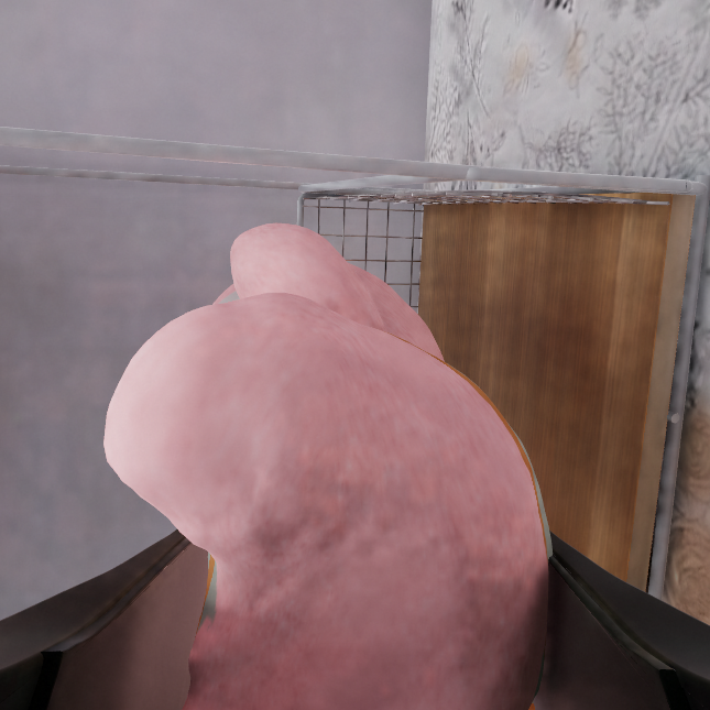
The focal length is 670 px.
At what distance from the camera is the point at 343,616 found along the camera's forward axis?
101 millimetres

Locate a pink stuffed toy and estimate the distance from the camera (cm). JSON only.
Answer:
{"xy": [297, 465], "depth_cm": 9.1}

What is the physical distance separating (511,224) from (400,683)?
0.212 m

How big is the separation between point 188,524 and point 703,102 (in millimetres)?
190

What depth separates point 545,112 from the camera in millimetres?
275

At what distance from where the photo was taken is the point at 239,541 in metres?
0.095

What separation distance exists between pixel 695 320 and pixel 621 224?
0.123ft

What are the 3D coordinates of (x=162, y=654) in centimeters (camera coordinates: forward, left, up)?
(11.1, 3.2, -4.9)

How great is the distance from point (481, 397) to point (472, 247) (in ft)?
0.683

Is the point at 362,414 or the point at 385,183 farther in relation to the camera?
the point at 385,183

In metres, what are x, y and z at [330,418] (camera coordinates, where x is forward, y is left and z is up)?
(0.093, 0.003, -0.009)

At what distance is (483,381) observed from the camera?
0.996ft

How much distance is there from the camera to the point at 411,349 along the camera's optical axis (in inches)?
4.39

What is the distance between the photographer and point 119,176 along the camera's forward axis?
1.065 feet

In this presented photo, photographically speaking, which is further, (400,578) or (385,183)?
(385,183)

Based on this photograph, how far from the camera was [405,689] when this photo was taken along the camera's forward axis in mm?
101

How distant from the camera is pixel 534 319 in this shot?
0.261 meters

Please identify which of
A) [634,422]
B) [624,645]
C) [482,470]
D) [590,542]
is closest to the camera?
[624,645]
